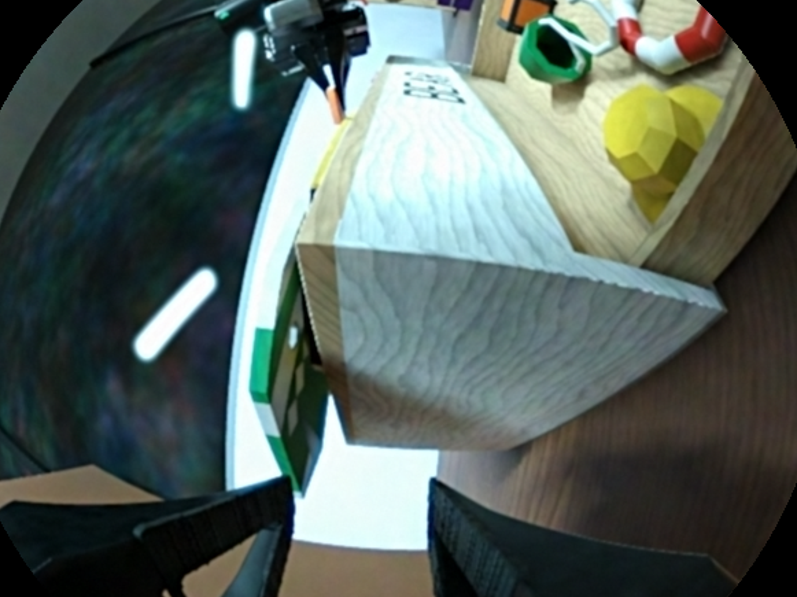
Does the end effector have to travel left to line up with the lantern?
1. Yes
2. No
2.
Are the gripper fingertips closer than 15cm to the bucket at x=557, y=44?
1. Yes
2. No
2.
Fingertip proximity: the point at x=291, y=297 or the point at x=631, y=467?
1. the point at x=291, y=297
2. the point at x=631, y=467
1.
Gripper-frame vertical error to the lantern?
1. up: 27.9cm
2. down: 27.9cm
1.
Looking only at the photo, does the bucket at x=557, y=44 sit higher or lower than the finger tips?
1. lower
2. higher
2.
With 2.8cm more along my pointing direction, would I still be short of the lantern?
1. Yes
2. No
1.
